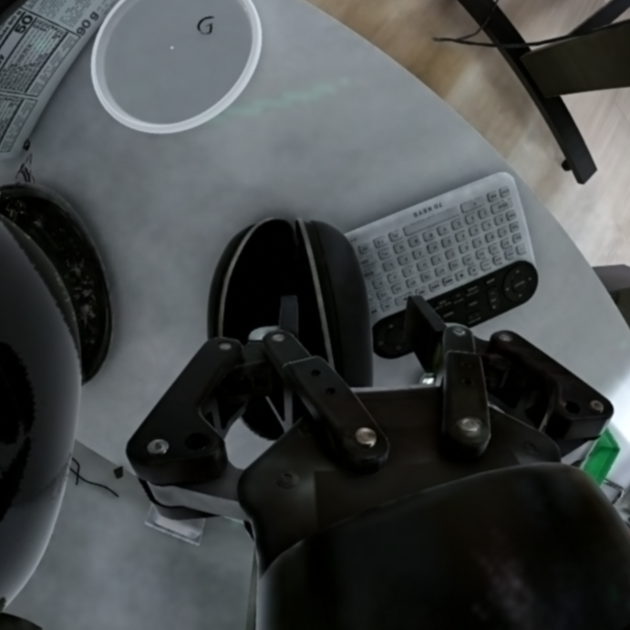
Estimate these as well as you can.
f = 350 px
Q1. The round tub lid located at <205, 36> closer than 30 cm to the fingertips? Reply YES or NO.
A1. YES.

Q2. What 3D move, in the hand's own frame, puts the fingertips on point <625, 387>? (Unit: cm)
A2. Right 38.0 cm, down 15.9 cm, forward 6.0 cm.

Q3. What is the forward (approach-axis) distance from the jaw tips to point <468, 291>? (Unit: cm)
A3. ~4.0 cm.

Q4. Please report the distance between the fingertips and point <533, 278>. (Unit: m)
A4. ~0.142 m.

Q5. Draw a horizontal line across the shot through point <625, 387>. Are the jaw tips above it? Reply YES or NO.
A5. YES.

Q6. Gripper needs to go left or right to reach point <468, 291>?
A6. Right.

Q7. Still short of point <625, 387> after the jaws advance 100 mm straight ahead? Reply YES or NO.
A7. NO.

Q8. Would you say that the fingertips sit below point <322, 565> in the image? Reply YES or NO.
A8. NO.

